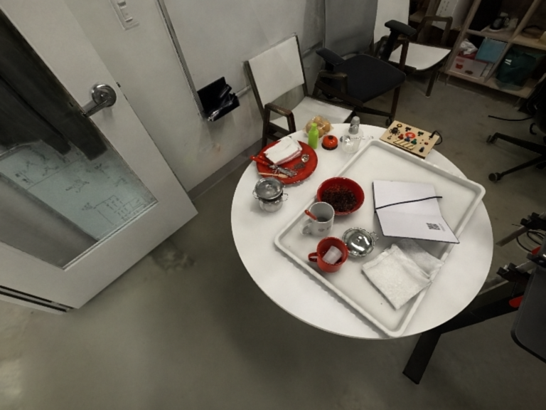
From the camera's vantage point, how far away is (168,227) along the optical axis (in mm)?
1709

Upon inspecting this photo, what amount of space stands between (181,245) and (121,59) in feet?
3.653

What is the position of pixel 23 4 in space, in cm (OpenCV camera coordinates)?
(-75.2, -60.4, 75.2)

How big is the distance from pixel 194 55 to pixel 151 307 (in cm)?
145.7

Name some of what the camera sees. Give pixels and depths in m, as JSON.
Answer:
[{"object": "office chair", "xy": [374, 79], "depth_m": 1.806}, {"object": "white mug", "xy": [328, 210], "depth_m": 0.838}, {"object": "book", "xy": [397, 216], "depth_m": 0.836}, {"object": "guest chair", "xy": [409, 58], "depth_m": 2.130}, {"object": "white cloth", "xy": [404, 269], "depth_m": 0.746}]

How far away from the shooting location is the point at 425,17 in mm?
2065

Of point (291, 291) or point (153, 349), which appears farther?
point (153, 349)

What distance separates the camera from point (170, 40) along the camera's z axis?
47.94 inches

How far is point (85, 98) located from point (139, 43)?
373 mm

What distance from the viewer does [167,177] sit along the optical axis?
1.478m

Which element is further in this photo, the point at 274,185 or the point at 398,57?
the point at 398,57

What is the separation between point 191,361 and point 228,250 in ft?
2.119

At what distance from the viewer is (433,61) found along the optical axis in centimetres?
201.3

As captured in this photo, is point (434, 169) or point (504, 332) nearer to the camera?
point (434, 169)

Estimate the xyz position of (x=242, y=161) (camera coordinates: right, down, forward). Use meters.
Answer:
(-0.261, -0.369, 2.105)

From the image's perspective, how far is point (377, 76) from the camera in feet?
5.981

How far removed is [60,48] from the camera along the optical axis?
33.79 inches

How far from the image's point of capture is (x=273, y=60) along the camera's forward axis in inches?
65.14
